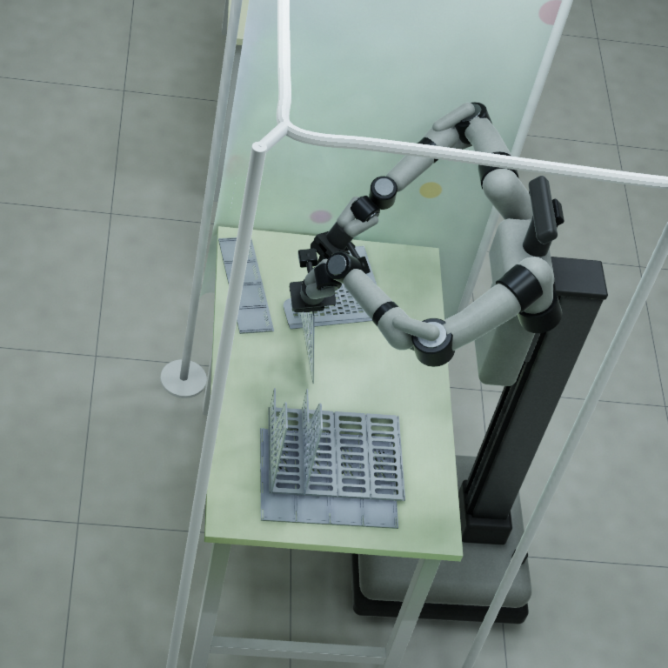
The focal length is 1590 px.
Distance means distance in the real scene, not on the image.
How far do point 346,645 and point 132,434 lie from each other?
3.152 ft

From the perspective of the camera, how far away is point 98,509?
14.699 ft

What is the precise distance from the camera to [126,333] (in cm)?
489.9

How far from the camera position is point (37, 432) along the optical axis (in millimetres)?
4613

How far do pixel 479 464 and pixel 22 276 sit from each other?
164.5 centimetres

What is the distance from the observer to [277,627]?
433.1cm

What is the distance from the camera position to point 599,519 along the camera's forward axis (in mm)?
4734

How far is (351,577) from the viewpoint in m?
4.39

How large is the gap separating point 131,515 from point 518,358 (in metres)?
1.33

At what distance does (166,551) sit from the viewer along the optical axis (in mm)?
4429

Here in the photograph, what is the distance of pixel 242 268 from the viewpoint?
2.82 metres

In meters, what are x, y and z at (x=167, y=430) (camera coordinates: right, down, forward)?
(-0.491, 0.286, 4.690)

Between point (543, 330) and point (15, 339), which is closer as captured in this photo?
point (543, 330)

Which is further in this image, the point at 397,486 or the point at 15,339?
the point at 15,339

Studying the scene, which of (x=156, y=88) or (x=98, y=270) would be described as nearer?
(x=98, y=270)

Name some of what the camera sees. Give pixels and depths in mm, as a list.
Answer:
- grey slotted panel [370,481]: 3764 mm

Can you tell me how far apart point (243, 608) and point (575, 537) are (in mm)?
1024

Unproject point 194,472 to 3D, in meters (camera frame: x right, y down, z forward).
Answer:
(-0.405, 0.402, 4.611)
